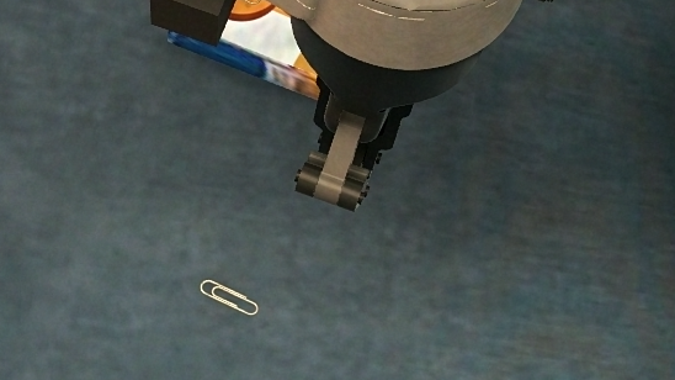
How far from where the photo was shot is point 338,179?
64.0 centimetres

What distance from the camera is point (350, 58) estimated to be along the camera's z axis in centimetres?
59.1

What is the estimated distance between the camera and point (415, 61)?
567 millimetres

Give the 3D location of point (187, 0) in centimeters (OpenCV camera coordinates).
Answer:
(-5.1, -6.5, 57.8)

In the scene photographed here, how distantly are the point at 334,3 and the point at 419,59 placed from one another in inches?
1.51

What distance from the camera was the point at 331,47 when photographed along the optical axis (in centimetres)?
59.3

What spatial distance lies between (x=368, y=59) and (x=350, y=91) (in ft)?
0.15

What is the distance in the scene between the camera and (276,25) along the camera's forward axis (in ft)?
2.71

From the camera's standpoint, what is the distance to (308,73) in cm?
81.9

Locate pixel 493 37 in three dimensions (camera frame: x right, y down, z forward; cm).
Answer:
(5.3, -5.2, 57.6)

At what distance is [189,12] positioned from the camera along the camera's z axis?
58.2 cm

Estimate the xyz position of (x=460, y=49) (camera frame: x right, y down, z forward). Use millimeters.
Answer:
(41, -47, 567)

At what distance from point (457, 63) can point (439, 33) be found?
0.05m

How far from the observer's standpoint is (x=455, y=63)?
0.60 metres

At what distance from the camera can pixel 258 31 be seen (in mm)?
824

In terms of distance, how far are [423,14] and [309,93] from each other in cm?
30.7
